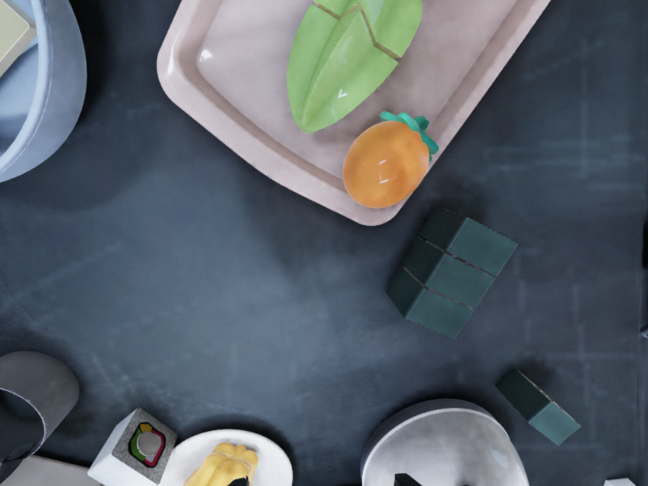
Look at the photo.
Q: Work out how far the tomato @ column 394, row 155 is from the camera's viewpoint.
A: The depth of the tomato @ column 394, row 155 is 14.6 cm.
Q: Depth reading at the dark green block @ column 425, row 267?
A: Looking through the camera, the dark green block @ column 425, row 267 is about 17.8 cm away.
Q: What distance is there between the dark green block @ column 425, row 267 and the green vegetable @ column 360, row 19?
A: Between the dark green block @ column 425, row 267 and the green vegetable @ column 360, row 19, the distance is 12.4 cm.
Q: Out of point column 642, row 134 and the green vegetable @ column 360, row 19, which one is the farther away?
A: Ranking point column 642, row 134 and the green vegetable @ column 360, row 19 by depth, the farther comes out as point column 642, row 134.
Q: From this vantage point, how far off is point column 48, row 415?
A: Looking through the camera, point column 48, row 415 is about 17.6 cm away.
Q: For this image, determine the depth of point column 206, row 245.
A: From where the picture was taken, point column 206, row 245 is about 18.8 cm away.
Q: distance from camera to point column 128, row 335?
A: In this image, the depth of point column 128, row 335 is roughly 19.8 cm.
